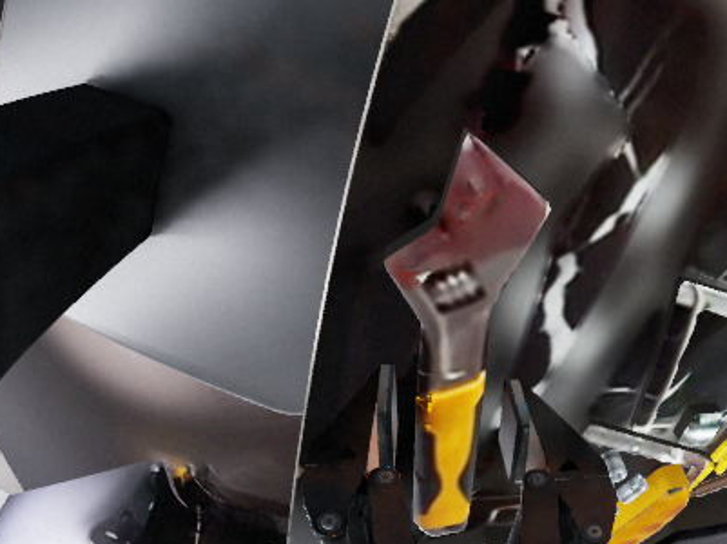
Along the viewing direction, how far away is the surface at (207,147) (millimetres)?
Approx. 414 mm.

If the end effector should aim straight at the surface at (207,147), what in-plane move is needed (millimetres)?
233 mm left, 43 mm up.

